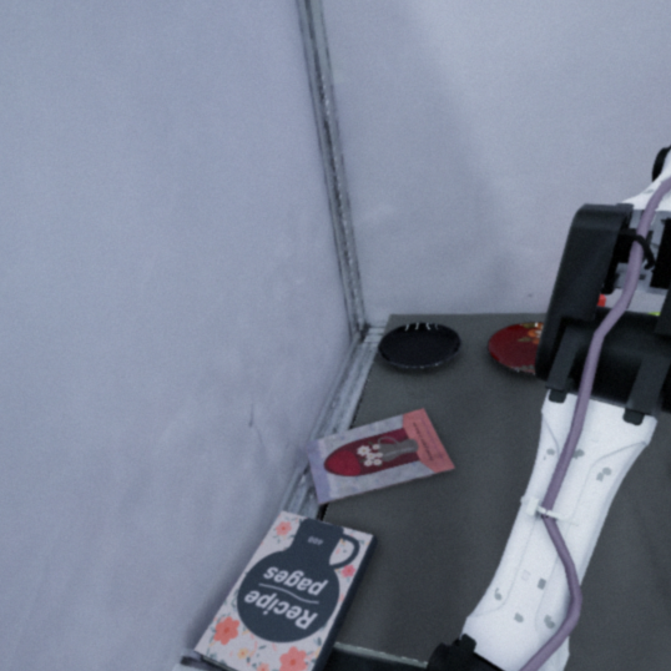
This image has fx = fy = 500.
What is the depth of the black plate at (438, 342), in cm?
90.4
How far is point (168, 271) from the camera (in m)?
0.50
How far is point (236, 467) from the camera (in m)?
0.64
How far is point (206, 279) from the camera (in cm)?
56.0
